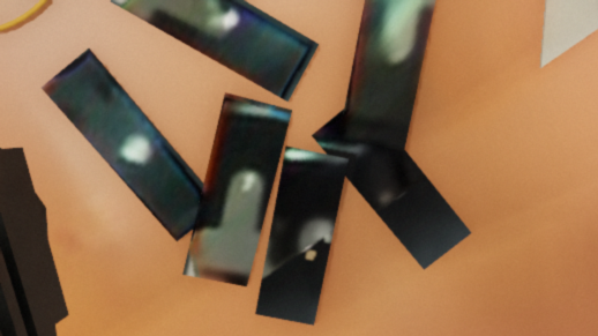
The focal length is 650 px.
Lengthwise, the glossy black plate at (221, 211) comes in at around 6 cm.
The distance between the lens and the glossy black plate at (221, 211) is 22 cm.
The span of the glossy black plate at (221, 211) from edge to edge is 2 cm.
